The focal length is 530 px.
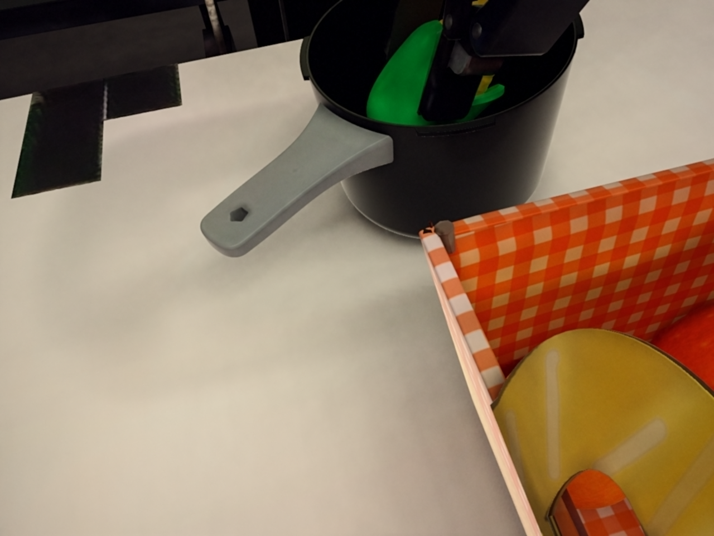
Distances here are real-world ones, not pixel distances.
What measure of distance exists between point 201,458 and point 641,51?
37.1cm

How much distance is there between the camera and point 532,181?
0.804ft

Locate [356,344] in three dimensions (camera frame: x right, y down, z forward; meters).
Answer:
(0.000, 0.034, 0.236)

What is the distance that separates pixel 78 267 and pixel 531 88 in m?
0.250

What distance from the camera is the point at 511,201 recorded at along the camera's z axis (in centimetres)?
24.2

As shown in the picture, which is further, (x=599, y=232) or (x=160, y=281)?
(x=160, y=281)

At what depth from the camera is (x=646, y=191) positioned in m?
0.150

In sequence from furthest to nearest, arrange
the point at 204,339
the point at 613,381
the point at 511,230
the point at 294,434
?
the point at 204,339, the point at 294,434, the point at 511,230, the point at 613,381

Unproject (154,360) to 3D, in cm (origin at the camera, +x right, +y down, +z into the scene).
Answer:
(-9.1, 4.2, 23.7)

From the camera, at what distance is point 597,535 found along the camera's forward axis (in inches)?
7.00

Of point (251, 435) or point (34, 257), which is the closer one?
point (251, 435)

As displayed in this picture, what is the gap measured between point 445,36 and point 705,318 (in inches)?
5.46

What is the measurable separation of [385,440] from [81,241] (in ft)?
0.636

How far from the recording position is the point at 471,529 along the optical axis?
0.621 ft

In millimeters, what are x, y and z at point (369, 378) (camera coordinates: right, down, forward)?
(5, 48, 226)

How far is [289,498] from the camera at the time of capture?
0.652 feet

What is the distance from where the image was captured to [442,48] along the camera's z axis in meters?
0.200

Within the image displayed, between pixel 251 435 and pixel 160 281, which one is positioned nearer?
pixel 251 435

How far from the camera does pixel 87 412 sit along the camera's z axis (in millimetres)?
224

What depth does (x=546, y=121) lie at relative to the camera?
213mm

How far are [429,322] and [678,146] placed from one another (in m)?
0.187

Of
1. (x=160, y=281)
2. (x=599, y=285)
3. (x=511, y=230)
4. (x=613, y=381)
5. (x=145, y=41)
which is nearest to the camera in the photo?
(x=613, y=381)

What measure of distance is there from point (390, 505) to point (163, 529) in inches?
3.32
